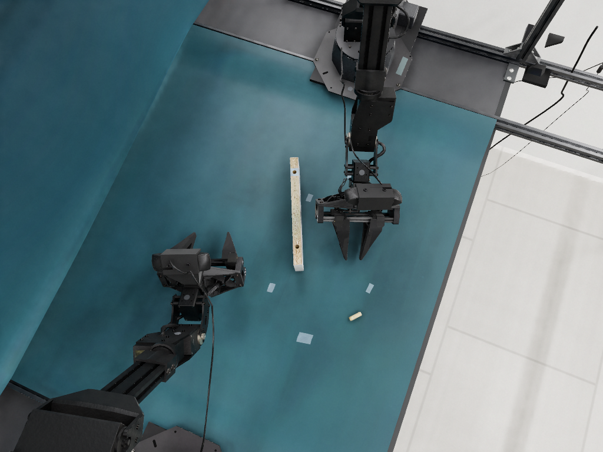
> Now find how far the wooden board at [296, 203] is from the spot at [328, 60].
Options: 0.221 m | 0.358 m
0.358 m
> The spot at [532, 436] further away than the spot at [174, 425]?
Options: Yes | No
Yes
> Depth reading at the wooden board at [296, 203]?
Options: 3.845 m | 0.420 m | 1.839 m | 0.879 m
0.879 m
